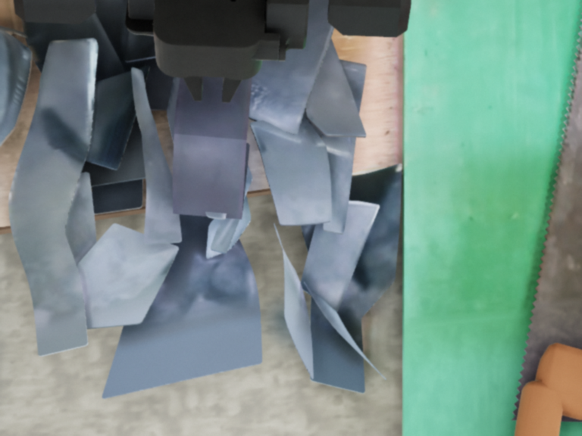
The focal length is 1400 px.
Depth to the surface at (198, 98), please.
73.1 cm.
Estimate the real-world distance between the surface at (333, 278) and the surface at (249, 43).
26.1 cm.
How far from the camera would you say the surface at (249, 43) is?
59.9 cm.
